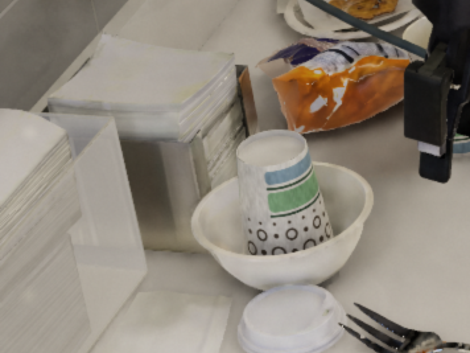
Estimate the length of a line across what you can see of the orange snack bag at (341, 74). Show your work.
Actual span ≈ 7.4 cm
Edge pixels: (331, 47), (359, 121)
Span in the image = √((359 - 331)² + (121 - 47)²) = 79 px
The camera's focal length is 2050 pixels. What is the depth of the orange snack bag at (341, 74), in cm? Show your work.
Depth = focal length · actual span / span in the image = 2050 · 7.4 / 79 = 192.0 cm
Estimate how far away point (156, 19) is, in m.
2.030
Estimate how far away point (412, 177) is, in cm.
186.7
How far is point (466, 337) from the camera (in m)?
1.648
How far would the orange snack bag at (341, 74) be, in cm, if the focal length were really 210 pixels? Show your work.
Depth = focal length · actual span / span in the image = 210 · 7.4 / 79 = 19.7 cm
